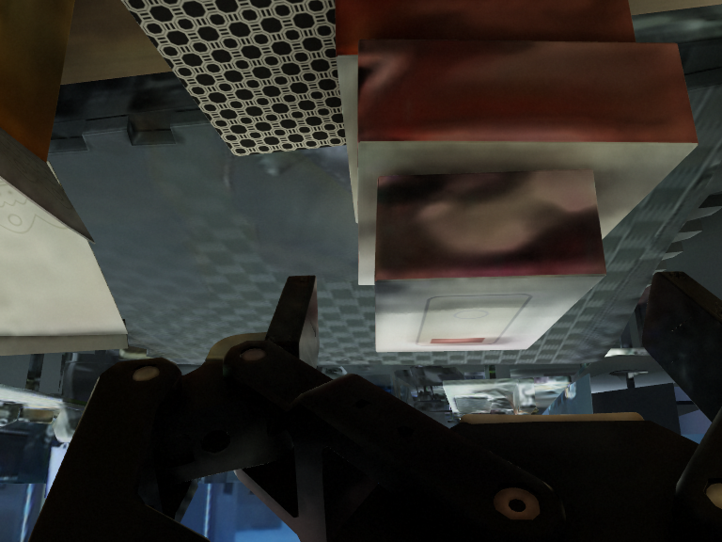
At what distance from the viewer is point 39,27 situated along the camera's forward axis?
0.618 feet

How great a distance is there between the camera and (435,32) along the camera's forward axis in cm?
13.5

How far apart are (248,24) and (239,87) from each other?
0.03 metres

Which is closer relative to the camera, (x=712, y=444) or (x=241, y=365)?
(x=712, y=444)

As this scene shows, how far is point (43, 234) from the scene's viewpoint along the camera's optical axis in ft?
0.68

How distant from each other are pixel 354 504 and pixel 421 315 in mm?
56

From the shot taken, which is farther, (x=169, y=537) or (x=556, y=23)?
(x=556, y=23)

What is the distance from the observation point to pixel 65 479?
8.3 centimetres

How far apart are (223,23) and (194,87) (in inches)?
1.22

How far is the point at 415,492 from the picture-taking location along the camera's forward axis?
78 millimetres

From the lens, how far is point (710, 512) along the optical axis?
7.1cm

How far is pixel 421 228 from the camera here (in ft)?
0.42

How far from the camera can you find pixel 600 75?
127 millimetres

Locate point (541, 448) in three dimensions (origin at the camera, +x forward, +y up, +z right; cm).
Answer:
(9.2, -2.7, 2.7)

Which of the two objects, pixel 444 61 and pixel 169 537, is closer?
pixel 169 537

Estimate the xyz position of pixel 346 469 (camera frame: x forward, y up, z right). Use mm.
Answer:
(98, -31, -2)

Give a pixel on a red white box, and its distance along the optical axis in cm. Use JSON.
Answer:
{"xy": [401, 103], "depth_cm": 12.4}

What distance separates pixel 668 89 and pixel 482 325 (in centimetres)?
6.8
